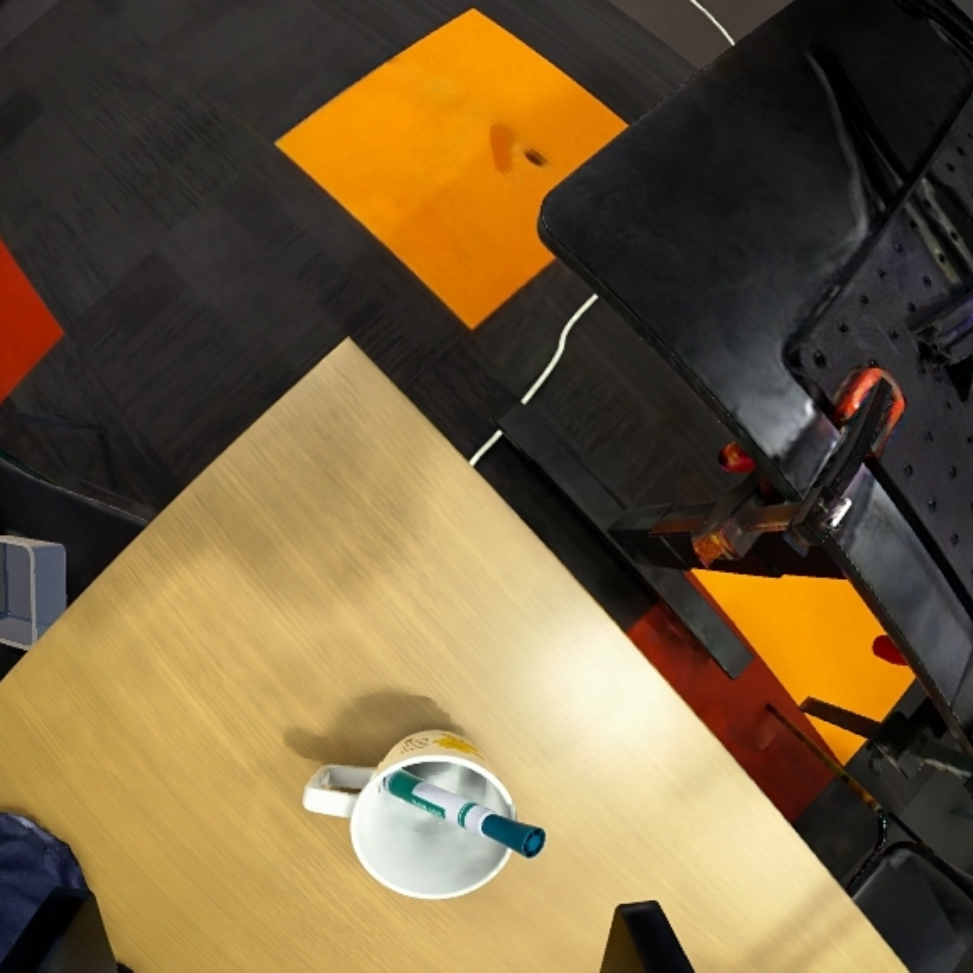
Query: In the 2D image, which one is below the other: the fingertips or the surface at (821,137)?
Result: The fingertips appear below the surface at (821,137) in the 2D image.
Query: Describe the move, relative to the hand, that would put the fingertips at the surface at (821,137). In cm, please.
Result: That's 26.2 cm to the right, 26.4 cm up and 21.9 cm forward.
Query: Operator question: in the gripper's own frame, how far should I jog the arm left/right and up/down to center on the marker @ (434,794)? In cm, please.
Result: In the tool frame, pointing the fingers straight at the marker @ (434,794) calls for a shift of 3.1 cm to the right and 13.9 cm down.
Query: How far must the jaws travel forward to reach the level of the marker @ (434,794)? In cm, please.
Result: Approximately 25.5 cm.
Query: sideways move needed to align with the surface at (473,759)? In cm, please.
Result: Approximately 5.2 cm to the right.
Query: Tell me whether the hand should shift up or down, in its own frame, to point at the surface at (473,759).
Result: In gripper coordinates, pointing straight at the surface at (473,759) requires the gripper to move down.
